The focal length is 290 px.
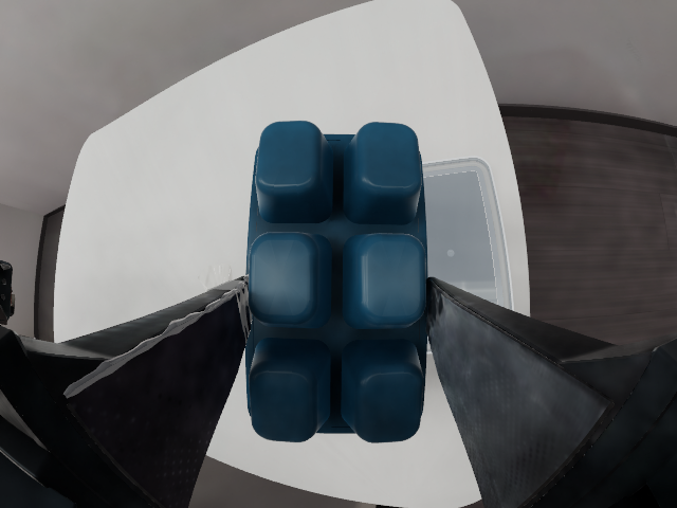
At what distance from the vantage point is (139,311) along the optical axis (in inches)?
10.08

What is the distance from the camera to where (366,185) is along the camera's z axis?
81 millimetres

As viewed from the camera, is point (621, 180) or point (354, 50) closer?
point (354, 50)

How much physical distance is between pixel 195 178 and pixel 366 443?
268mm

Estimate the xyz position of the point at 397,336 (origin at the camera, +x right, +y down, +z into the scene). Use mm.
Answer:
(20, 28, 96)

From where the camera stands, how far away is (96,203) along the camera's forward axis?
0.33 metres

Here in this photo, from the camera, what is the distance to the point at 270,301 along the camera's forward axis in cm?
7.5

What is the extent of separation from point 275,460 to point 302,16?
0.74 metres

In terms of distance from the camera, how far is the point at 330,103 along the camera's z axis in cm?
21.4

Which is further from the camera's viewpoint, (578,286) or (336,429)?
(578,286)

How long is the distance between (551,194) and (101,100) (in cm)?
146.1

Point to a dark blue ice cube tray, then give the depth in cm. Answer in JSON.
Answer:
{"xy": [348, 199], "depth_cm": 9.4}

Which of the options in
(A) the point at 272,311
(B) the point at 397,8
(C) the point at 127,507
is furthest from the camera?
(B) the point at 397,8

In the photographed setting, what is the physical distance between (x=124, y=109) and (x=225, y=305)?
1111mm

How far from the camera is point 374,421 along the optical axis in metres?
0.07

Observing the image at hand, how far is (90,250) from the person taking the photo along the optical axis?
321 millimetres

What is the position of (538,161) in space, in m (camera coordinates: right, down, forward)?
(0.602, -0.278, 0.701)

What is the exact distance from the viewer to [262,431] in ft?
0.23
